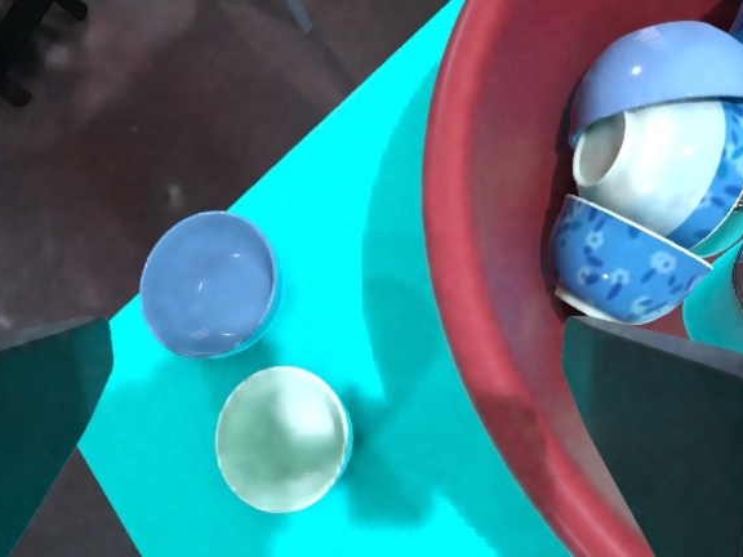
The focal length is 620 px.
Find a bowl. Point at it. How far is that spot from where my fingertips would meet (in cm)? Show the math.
Where the fingertips would meet: pixel (337, 345), depth ≈ 11.8 cm
Bowl: pixel (297, 460), depth ≈ 39.0 cm
Ahead = object depth - fingertip depth = 39.0 - 11.8 = 27.2 cm
Right of the fingertips ≈ -3.2 cm
Down from the fingertips ≈ 10.2 cm
Distance = √(ahead² + right² + down²) = √(27.2² + (-3.2)² + 10.2²) = 29.2 cm
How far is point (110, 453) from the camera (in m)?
0.434
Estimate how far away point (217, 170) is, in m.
1.283
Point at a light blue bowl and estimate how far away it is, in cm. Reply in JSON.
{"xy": [619, 88], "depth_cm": 30.0}
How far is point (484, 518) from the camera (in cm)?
35.9
